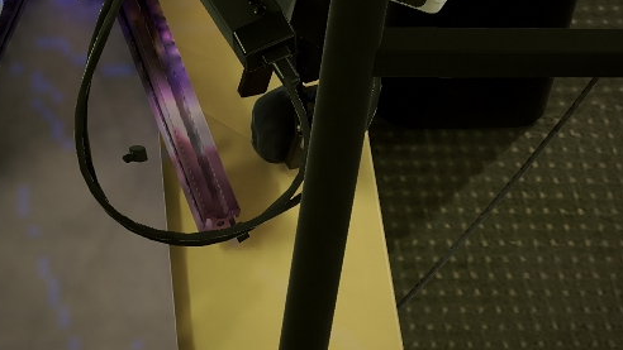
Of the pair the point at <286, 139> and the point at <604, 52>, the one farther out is the point at <286, 139>.
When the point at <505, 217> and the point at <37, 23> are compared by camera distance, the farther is the point at <505, 217>.
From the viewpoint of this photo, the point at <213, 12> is 1.6 m away.
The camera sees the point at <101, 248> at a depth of 1.7 m.
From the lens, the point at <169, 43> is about 1.8 m away.
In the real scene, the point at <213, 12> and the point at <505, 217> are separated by 1.3 m, point to point.
